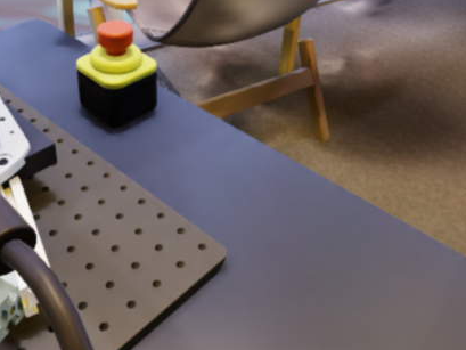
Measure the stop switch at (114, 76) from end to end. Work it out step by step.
Real size: about 9.1 cm
Edge pixels: (98, 44), (136, 117)
Apparent size = sqrt((136 - 98)^2 + (117 - 44)^2) = 82 px
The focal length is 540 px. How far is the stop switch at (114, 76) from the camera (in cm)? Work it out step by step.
Distance from the camera = focal length * real size / apparent size = 540 * 9.1 / 82 = 59.9 cm
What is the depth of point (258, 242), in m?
0.473
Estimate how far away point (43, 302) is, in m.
0.263
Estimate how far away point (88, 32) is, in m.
2.259
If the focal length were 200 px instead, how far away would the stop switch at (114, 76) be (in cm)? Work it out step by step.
Distance from the camera = focal length * real size / apparent size = 200 * 9.1 / 82 = 22.2 cm
